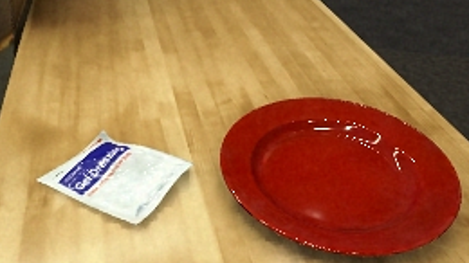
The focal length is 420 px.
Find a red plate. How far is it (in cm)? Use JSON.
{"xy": [321, 143], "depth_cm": 52.3}
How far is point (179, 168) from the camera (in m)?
0.465
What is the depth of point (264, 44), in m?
0.731
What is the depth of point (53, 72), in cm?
63.6
